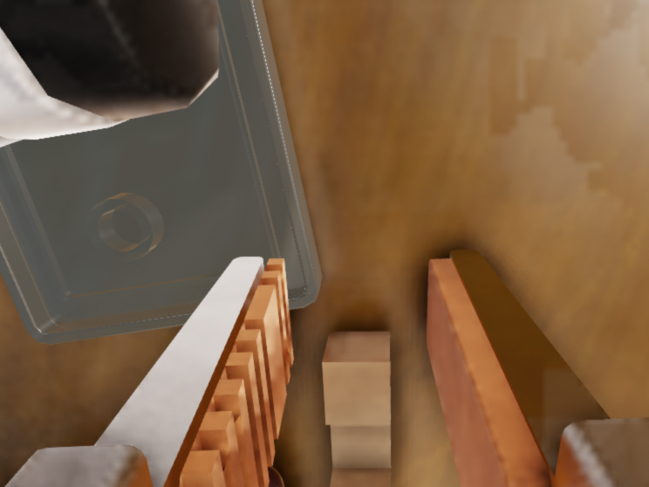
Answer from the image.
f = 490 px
the point at (505, 10) horizontal side vs hand = right
finger alignment to the point at (423, 86) (centimeters; positive means left and up) = [-0.9, 2.9]
Aim at the point at (351, 13) image vertical direction = up
gripper-frame up/down to the point at (505, 10) (centimeters; positive means up) = 3.8
the point at (423, 86) depth along approach from fingertips (centimeters) = 0.5
